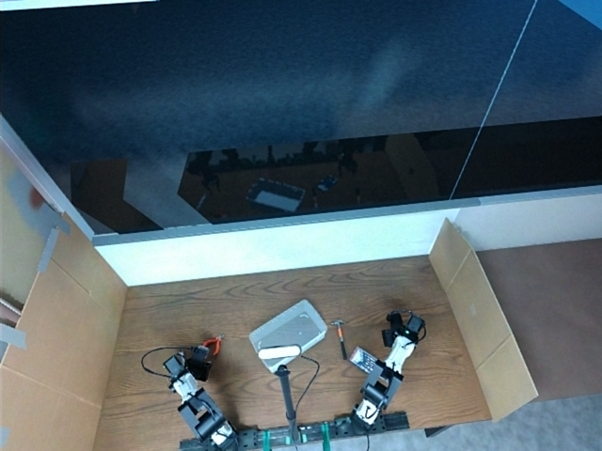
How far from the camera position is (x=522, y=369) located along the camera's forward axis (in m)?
1.230

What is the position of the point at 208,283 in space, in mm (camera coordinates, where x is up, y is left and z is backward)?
(-302, 483, -1846)

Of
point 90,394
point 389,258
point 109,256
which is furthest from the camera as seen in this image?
point 389,258

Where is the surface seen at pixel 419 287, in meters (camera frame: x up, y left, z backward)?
(-0.319, -0.601, -1.802)

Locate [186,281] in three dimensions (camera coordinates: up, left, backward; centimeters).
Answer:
(-29.3, 59.9, -185.6)

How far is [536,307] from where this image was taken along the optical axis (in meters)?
1.722

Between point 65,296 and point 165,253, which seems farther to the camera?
point 165,253

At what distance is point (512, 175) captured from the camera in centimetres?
155.7

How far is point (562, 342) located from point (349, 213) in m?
1.138

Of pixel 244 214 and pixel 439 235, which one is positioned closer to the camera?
pixel 244 214

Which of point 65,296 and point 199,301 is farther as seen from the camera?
point 199,301

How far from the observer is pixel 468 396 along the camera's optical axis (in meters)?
1.482

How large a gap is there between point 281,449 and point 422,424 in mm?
963

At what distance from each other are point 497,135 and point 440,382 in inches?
41.19

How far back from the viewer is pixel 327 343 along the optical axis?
1635 mm

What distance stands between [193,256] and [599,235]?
2209mm

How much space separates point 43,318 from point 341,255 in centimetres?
127.1

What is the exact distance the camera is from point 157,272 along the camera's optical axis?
1.775m

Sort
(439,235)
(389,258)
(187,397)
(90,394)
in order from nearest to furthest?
(187,397) < (90,394) < (439,235) < (389,258)

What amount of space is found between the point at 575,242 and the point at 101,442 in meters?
2.493

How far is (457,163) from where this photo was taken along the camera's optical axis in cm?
146.4

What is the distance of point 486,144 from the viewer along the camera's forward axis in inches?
54.99

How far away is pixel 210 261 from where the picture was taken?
1755mm
